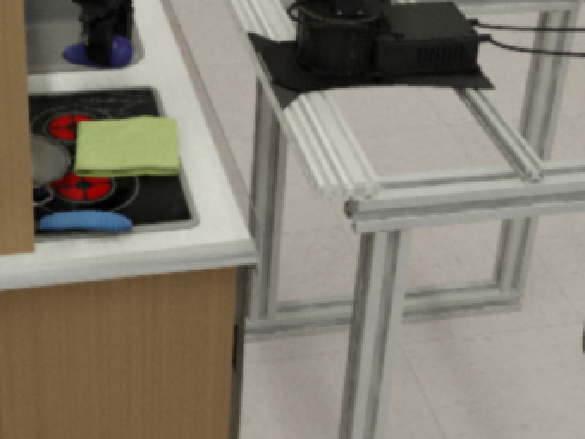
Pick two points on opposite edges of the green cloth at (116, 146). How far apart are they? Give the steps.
Real size ≈ 10.3 cm
Edge pixels: (75, 148), (177, 145)
Size in the image = √((177 - 75)² + (148 - 145)²) = 102 px
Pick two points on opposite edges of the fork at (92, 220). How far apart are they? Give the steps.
Real size ≈ 8.1 cm
Edge pixels: (41, 219), (130, 221)
Size in the image = √((130 - 41)² + (221 - 219)²) = 89 px
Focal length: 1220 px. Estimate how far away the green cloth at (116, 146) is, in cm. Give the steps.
Distance = focal length × real size / size in the image = 1220 × 10.3 / 102 = 123.2 cm
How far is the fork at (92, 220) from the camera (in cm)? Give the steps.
Distance = focal length × real size / size in the image = 1220 × 8.1 / 89 = 111.0 cm
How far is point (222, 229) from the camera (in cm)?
116.0
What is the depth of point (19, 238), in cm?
110.1
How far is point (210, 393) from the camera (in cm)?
122.8
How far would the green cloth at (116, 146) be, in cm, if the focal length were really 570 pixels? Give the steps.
Distance = focal length × real size / size in the image = 570 × 10.3 / 102 = 57.6 cm
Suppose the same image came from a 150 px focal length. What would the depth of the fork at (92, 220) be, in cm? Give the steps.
Distance = focal length × real size / size in the image = 150 × 8.1 / 89 = 13.7 cm
